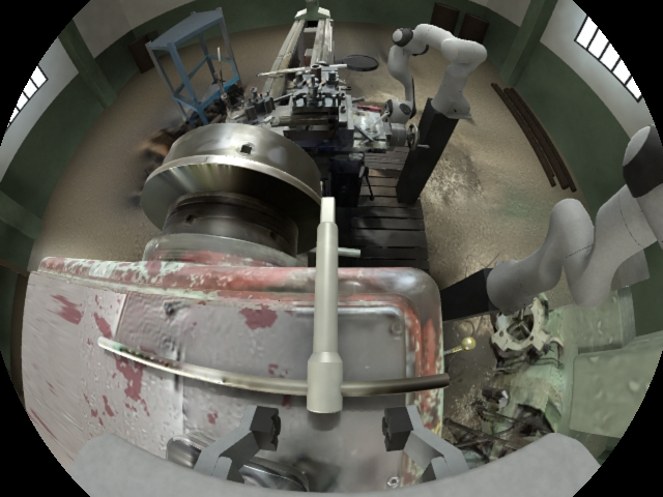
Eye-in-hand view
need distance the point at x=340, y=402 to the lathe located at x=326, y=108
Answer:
66.4 cm
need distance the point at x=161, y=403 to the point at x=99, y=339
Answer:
9.9 cm
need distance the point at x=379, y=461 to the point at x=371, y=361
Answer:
9.1 cm
